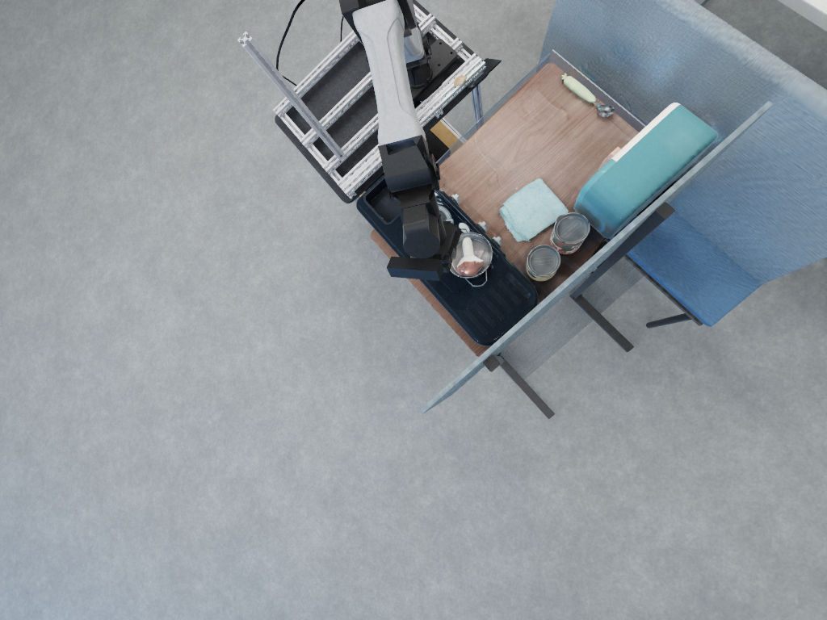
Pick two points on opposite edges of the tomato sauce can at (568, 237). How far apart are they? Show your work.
Physical size ≈ 9.5 cm
Edges: (564, 254), (576, 212)
Size in the image = √((576 − 564)² + (254 − 212)²) = 44 px
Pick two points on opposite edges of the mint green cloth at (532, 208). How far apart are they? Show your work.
Physical size ≈ 12.3 cm
Edges: (507, 228), (553, 193)
Size in the image = √((553 − 507)² + (228 − 193)²) = 58 px
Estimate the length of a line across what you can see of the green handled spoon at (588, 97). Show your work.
Physical size ≈ 14.1 cm
Edges: (562, 78), (611, 114)
Size in the image = √((611 − 562)² + (114 − 78)²) = 61 px
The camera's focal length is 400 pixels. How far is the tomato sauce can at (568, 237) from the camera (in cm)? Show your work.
Distance from the camera = focal length × physical size / size in the image = 400 × 9.5 / 44 = 86.4 cm
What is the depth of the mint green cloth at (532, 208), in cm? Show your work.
Distance from the camera = focal length × physical size / size in the image = 400 × 12.3 / 58 = 84.8 cm
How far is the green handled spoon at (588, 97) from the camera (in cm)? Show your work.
Distance from the camera = focal length × physical size / size in the image = 400 × 14.1 / 61 = 92.5 cm
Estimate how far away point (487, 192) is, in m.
0.922
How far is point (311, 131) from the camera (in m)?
1.046
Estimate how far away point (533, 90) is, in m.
0.925
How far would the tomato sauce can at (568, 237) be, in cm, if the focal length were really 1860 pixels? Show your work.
Distance from the camera = focal length × physical size / size in the image = 1860 × 9.5 / 44 = 401.6 cm
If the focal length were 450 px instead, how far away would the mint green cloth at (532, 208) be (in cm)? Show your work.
Distance from the camera = focal length × physical size / size in the image = 450 × 12.3 / 58 = 95.4 cm
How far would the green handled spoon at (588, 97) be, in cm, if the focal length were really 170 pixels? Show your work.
Distance from the camera = focal length × physical size / size in the image = 170 × 14.1 / 61 = 39.3 cm
